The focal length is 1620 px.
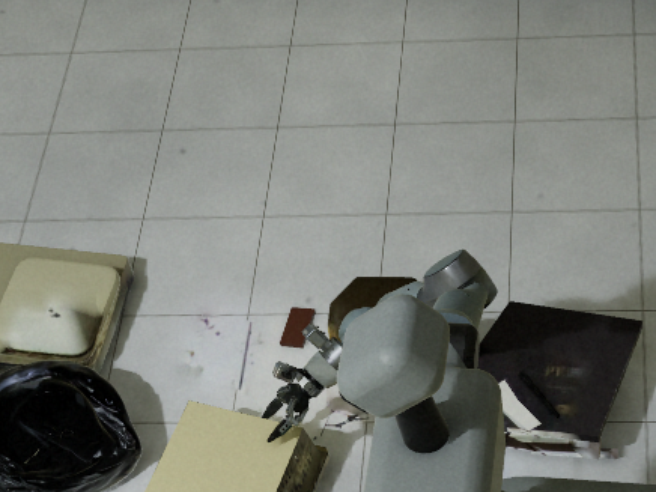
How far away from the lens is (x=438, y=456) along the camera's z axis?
250.7cm

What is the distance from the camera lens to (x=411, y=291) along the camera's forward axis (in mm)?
3162

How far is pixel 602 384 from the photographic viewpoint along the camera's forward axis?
11.118 feet

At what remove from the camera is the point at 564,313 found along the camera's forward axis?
3.52 m

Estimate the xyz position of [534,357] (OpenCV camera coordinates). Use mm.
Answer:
(442, 238, 3458)

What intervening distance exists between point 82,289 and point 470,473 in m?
1.51

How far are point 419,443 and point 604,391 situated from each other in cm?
98.3

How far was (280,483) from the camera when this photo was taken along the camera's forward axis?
10.789ft

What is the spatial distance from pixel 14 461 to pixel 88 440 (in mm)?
160

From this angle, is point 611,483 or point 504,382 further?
point 504,382

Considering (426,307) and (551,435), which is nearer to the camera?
(426,307)

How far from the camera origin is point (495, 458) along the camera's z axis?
100.64 inches

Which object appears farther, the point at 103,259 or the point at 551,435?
the point at 103,259

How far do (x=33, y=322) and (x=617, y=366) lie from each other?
4.308 feet

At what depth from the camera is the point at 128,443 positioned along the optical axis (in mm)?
3453

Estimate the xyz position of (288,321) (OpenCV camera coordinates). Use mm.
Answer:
(-92, 173, 3734)

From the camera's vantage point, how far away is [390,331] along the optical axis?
2321 mm
